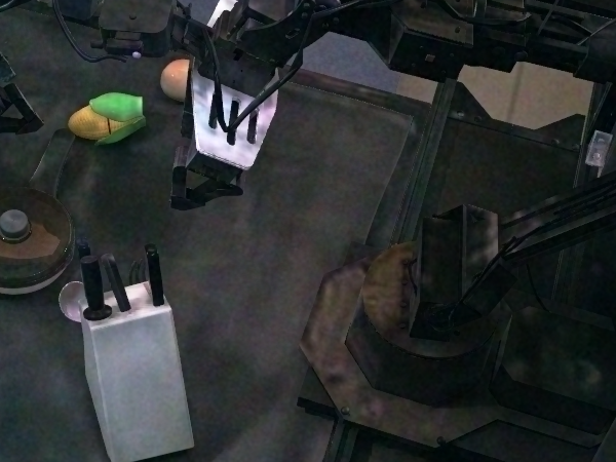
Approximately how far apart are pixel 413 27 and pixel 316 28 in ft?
0.21

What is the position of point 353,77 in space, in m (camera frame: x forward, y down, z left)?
(2.408, -0.301, -0.090)

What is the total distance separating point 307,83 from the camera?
136.7 cm

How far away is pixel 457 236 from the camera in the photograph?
105.7 centimetres

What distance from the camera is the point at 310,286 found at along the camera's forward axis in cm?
120.7

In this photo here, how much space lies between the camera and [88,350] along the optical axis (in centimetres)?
104.7

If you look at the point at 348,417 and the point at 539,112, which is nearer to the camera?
the point at 348,417

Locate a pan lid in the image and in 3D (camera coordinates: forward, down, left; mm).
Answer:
(29, 252), at (1145, 20, 262)

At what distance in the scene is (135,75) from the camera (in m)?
1.35

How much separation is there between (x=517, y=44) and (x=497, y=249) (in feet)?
0.79

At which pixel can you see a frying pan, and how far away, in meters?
(53, 168), 1.224 meters

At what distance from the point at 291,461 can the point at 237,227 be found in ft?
0.86

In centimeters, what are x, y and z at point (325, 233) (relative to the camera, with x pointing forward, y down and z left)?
(124.7, 0.3, -1.8)

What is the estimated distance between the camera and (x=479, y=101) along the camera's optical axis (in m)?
2.41

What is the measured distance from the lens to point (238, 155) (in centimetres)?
83.9

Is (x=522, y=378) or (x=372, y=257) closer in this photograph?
(x=522, y=378)

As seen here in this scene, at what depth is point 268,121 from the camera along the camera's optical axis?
86.9 cm

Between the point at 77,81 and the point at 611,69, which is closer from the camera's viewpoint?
the point at 611,69

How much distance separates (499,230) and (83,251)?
13.64 inches
